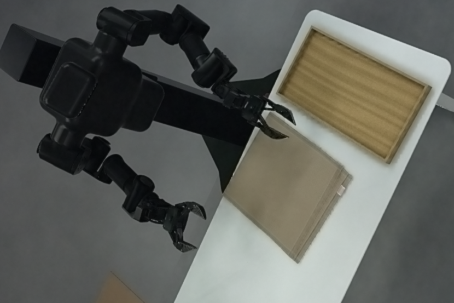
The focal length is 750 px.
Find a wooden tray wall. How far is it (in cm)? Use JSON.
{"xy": [310, 113], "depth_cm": 241.9}
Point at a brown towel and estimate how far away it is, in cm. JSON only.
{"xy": [265, 178], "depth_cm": 249.8}
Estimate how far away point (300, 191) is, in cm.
239.7
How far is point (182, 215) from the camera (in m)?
2.388
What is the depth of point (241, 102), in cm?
238.8
